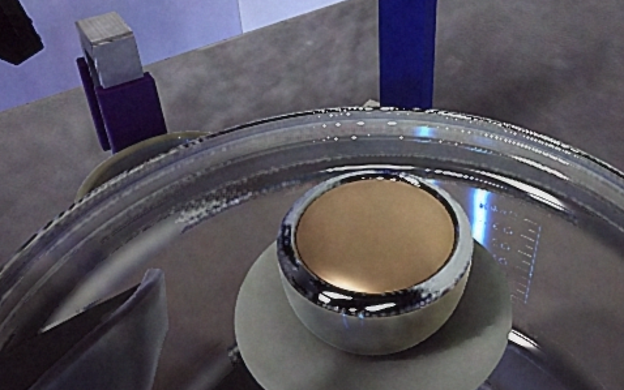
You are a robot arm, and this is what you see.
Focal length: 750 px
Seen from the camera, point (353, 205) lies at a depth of 180 mm.
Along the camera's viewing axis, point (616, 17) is 604 mm out.
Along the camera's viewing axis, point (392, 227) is 174 mm out.
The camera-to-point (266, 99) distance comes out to 544 mm.
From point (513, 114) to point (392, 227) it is 367 mm.
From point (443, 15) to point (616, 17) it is 152 mm.
